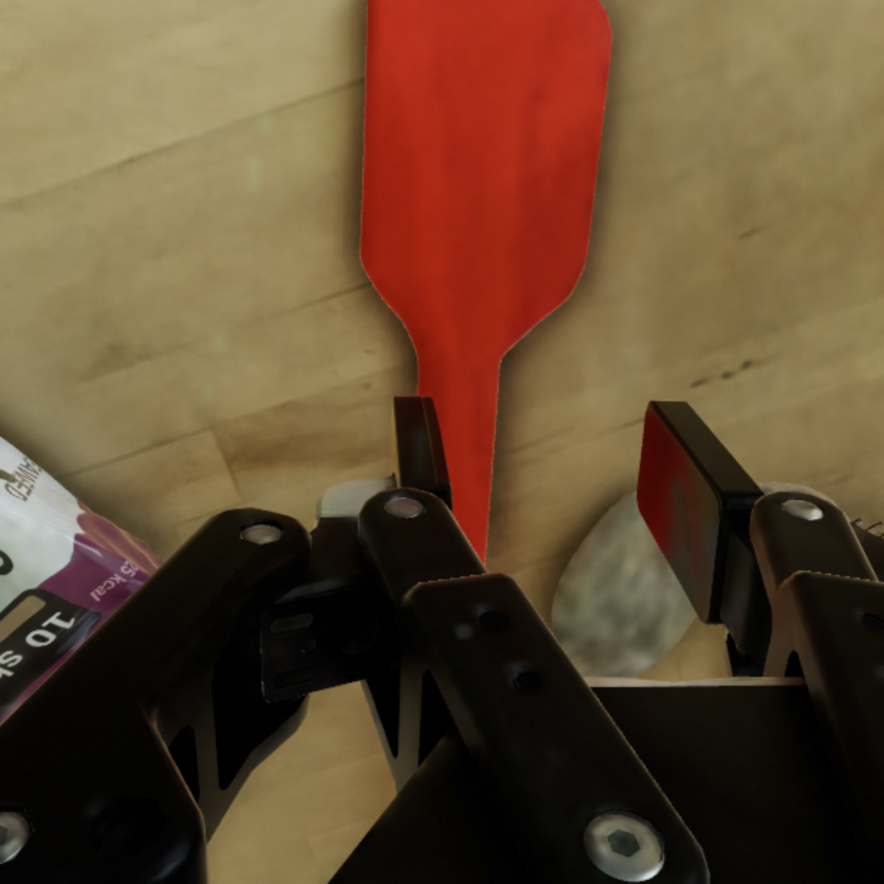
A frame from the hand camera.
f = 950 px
**Q: in the tool frame, how should the end effector translate to align with point <403, 112>? Answer in meters.**
0.02 to the left, then 0.05 up

**Should you shift left or right to be lined up with point <16, 624>?**
left

**By how much should the gripper move forward to bring its tips level with the red spatula at <498, 61>? Answer in meters. Leave out the unit.**
0.07

**Up or down from the gripper's aim in the wrist cam: how far to the red spatula at <498, 61>? Answer in meters.**
0.06 up

**How far does the arm still need to advance before the fingertips are even with point <403, 112>? Answer in meters. Leave out the unit.**
0.07

